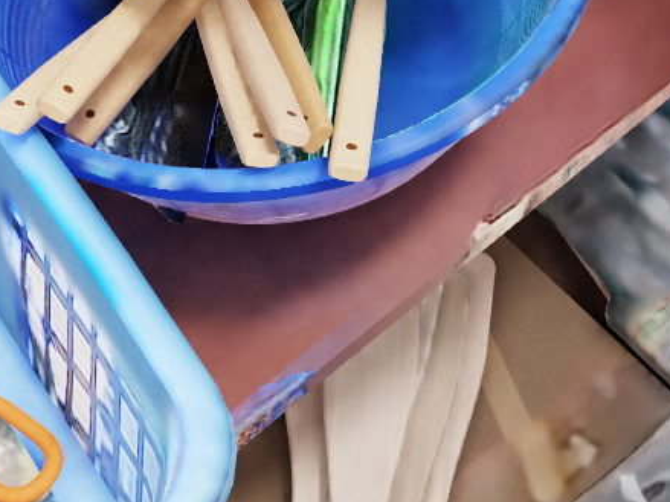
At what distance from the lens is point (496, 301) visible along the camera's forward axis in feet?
4.123

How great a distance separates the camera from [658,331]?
1.200 m

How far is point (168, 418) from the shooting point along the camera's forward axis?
626 mm

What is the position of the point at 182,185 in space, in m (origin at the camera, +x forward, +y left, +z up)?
(0.676, 0.066, 0.029)

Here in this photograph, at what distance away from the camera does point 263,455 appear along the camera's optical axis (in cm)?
120.1

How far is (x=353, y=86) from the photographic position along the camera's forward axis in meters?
0.696

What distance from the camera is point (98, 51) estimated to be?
0.701m

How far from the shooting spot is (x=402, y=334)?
1183 millimetres

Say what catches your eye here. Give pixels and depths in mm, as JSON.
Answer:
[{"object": "wooden utensils", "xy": [373, 386], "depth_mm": 1163}]

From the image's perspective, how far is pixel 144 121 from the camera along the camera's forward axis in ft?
2.645
